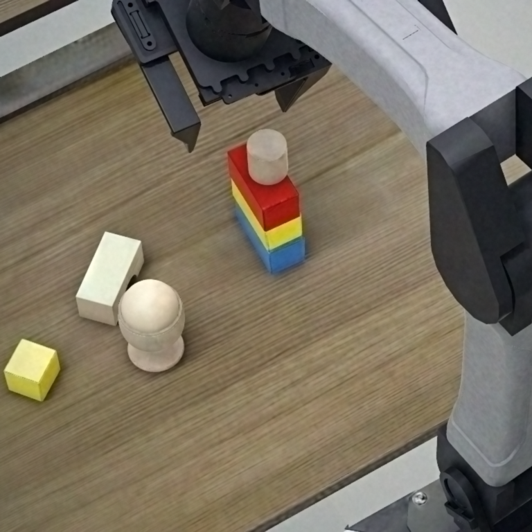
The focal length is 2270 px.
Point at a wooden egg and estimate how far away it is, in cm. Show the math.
Pixel: (161, 304)
Opposite edges: (121, 305), (178, 305)
Size in pixels = 178 - 121 = 57 px
Actual size ≈ 4.1 cm
Depth = focal length * actual size / size in pixels = 2270 * 4.1 / 57 = 163.3 cm
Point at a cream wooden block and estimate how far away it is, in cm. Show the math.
Pixel: (120, 263)
Opposite edges: (92, 319), (128, 237)
Size in pixels = sqrt((128 - 92)^2 + (319 - 237)^2) = 90 px
Actual size ≈ 6.7 cm
Depth = focal length * actual size / size in pixels = 2270 * 6.7 / 90 = 169.0 cm
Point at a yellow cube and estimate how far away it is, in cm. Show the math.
Pixel: (37, 363)
Opposite edges: (20, 393), (43, 346)
Size in pixels = sqrt((43 - 20)^2 + (393 - 346)^2) = 52 px
Actual size ≈ 4.0 cm
Depth = focal length * actual size / size in pixels = 2270 * 4.0 / 52 = 174.6 cm
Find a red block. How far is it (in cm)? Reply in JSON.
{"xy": [258, 197], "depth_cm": 165.9}
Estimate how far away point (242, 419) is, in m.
1.66
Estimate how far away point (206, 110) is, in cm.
181.4
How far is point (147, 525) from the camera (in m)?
1.61
